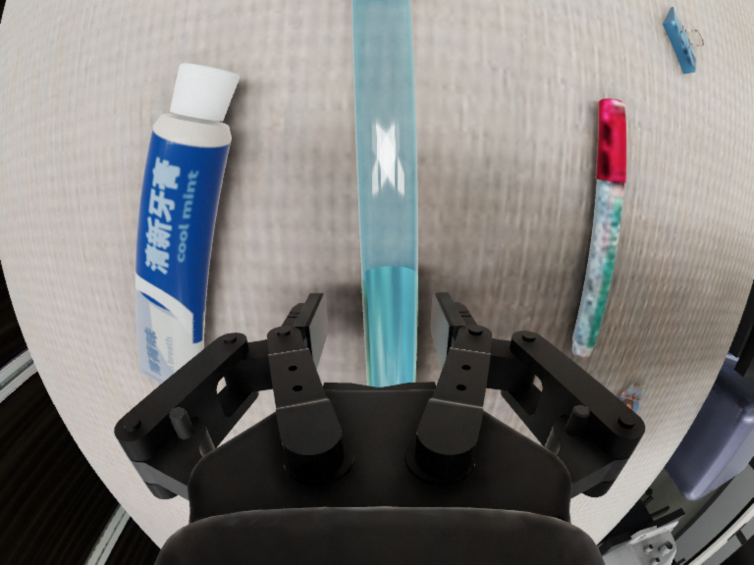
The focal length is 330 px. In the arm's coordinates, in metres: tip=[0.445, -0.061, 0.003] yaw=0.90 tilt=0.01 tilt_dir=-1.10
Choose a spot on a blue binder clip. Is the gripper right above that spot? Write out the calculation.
Blue binder clip: pixel (682, 65)
Where the gripper would land: (379, 302)
Gap right in the picture ≈ 0.191 m
Gap up in the picture ≈ 0.155 m
Picture right, in the arm's axes = (cos(yaw), sin(yaw)) = (cos(0.90), sin(0.90)) = (0.622, 0.783)
Picture up, in the arm's axes = (-sin(yaw), cos(yaw)) = (-0.783, 0.622)
Move = gap right × picture right + gap up × picture up = 0.191 × (0.622, 0.783) + 0.155 × (-0.783, 0.622) = (-0.003, 0.246) m
Target = tip + move = (0.445, -0.061) + (-0.003, 0.246) = (0.442, 0.185) m
Length of the move = √((-0.003)² + 0.246²) = 0.246 m
Lined up (within 0.02 m)? 0.246 ≥ 0.02, so no
